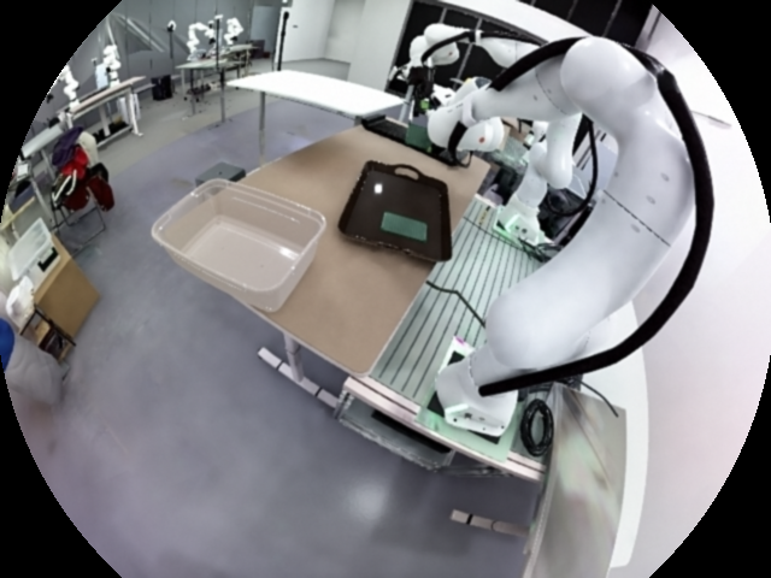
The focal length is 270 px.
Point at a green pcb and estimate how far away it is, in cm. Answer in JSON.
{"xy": [389, 219], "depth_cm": 69.4}
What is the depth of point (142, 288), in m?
1.287
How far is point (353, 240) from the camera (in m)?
0.626
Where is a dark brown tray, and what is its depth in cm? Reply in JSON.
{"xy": [374, 202], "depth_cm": 72.7}
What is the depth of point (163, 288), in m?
1.339
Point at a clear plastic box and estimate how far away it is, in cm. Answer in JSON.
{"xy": [270, 246], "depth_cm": 55.4}
